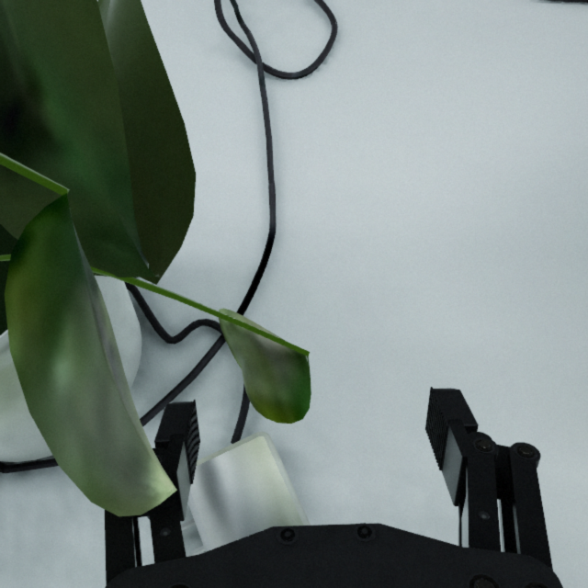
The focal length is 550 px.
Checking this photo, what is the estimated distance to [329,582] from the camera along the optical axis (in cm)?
10.9

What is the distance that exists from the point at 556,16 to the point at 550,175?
0.559 ft

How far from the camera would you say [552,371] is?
1.001 feet

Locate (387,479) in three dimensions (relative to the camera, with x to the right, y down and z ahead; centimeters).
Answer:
(4.7, 9.4, 27.9)

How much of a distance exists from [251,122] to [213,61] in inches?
2.89

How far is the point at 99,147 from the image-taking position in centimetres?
11.9

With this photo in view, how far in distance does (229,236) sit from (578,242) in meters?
0.22

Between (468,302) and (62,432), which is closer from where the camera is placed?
(62,432)

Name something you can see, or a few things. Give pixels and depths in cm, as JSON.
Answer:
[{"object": "black cable", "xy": [235, 6], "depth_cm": 43.5}]

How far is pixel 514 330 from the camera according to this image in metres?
0.32

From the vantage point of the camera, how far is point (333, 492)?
27.6 cm

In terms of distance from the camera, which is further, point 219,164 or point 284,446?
point 219,164

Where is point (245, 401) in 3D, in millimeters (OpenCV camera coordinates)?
(-25, 56, 284)

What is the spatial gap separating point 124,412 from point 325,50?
379mm

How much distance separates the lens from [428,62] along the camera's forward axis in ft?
1.40

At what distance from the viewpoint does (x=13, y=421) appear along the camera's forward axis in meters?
0.22

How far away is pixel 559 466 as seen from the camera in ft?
0.92

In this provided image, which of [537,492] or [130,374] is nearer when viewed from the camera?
[537,492]
